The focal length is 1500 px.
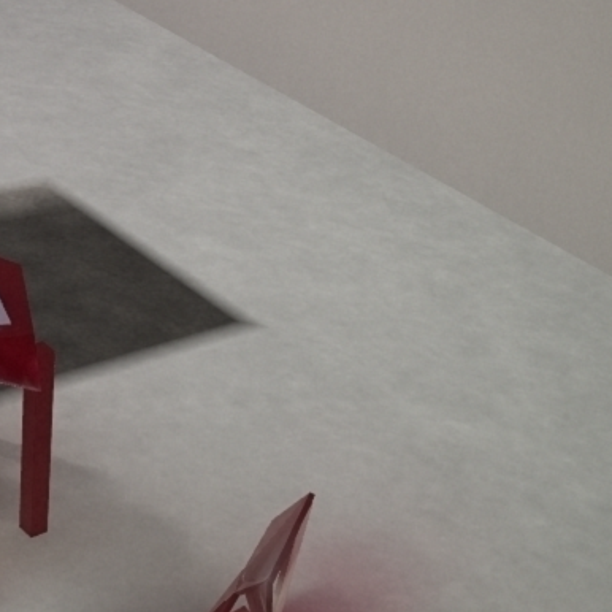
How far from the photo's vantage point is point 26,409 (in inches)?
80.37

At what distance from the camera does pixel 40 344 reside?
2001 mm

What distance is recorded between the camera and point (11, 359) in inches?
76.19

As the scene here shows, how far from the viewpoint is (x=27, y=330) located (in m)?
1.962

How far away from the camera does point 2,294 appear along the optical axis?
202.5cm

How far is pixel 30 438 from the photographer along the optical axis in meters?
2.057

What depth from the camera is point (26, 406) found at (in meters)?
2.038

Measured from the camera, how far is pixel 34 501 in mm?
2116
